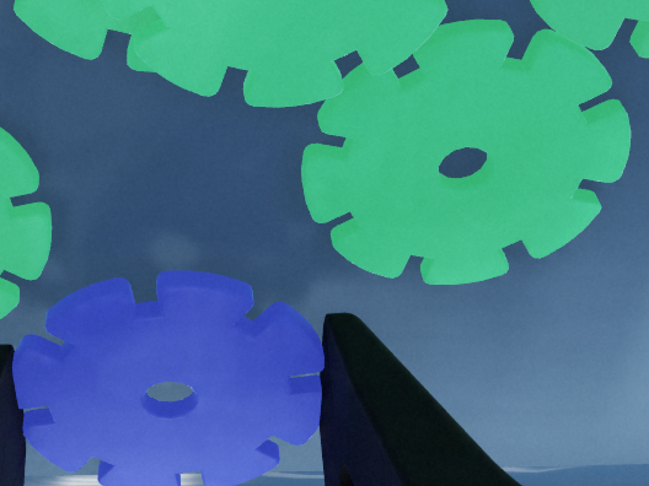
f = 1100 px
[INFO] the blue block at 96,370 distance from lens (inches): 4.3
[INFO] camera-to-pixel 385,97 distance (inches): 4.3
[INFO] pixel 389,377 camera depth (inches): 3.7
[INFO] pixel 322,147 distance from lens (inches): 4.5
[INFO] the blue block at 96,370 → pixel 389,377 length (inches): 1.2
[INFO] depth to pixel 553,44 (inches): 4.2
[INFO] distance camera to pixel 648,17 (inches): 4.2
